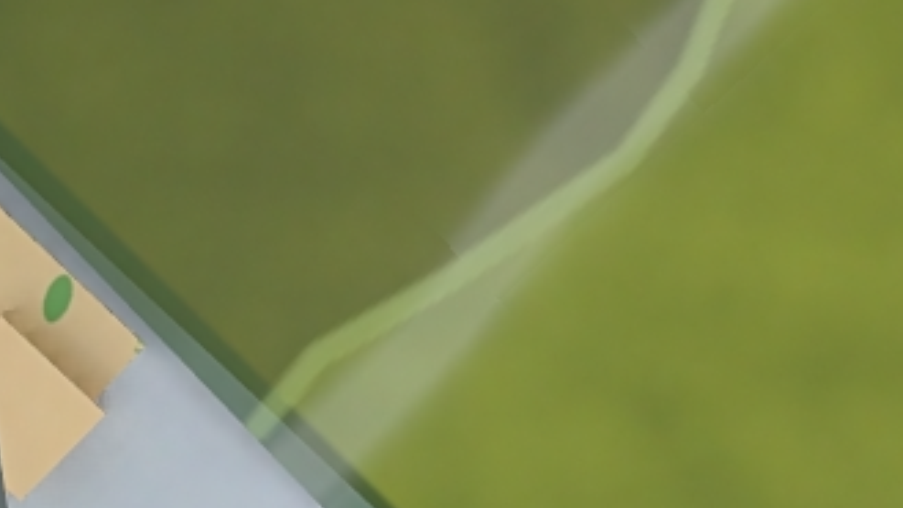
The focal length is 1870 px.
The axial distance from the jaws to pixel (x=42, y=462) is 4.4 inches.
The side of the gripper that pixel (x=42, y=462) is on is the left.
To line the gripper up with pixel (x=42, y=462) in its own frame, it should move 2.7 inches to the left and 2.7 inches down.
